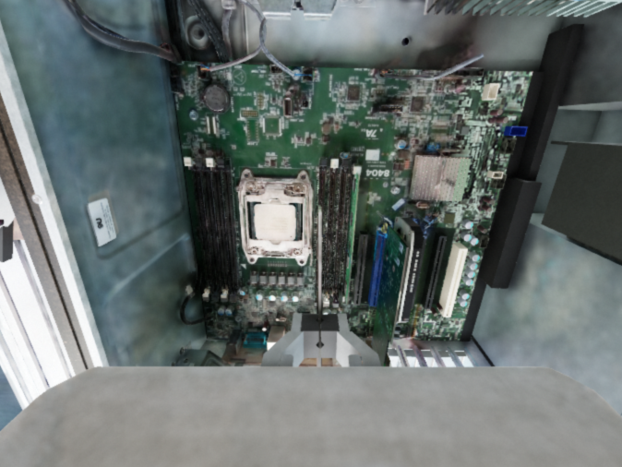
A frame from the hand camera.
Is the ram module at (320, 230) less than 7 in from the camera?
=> yes
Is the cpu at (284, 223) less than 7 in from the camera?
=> no
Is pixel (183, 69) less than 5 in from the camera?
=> no
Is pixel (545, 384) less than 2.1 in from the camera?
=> no
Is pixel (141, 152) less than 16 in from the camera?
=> yes
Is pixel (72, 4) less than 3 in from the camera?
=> no
